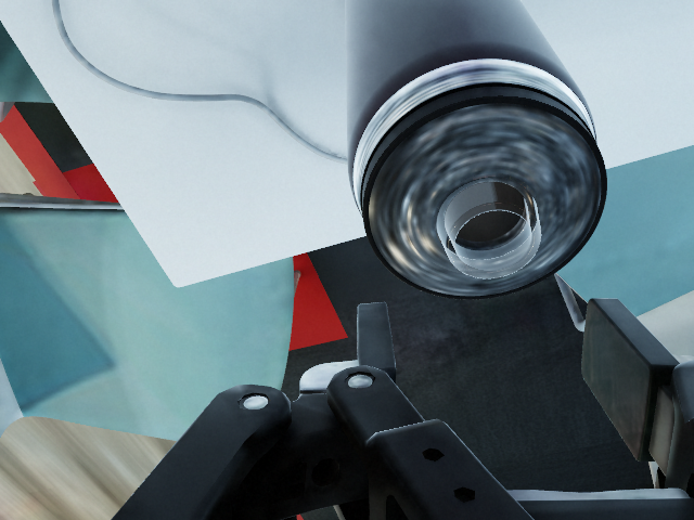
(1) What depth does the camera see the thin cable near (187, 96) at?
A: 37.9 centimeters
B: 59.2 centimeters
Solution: A: 37.9 centimeters
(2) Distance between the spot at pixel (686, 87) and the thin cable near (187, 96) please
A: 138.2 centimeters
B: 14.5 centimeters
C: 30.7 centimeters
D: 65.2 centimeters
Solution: C: 30.7 centimeters
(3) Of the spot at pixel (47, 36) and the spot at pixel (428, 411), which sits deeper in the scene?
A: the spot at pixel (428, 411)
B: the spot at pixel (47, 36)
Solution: A: the spot at pixel (428, 411)
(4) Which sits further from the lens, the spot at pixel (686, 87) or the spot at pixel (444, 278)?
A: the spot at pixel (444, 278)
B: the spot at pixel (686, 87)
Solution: B: the spot at pixel (686, 87)
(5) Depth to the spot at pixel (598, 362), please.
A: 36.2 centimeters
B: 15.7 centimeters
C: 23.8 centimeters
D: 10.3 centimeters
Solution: B: 15.7 centimeters
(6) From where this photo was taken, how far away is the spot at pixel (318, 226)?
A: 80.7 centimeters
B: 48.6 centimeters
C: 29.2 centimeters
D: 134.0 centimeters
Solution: B: 48.6 centimeters
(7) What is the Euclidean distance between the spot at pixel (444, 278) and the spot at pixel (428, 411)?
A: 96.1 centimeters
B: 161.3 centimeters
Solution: B: 161.3 centimeters
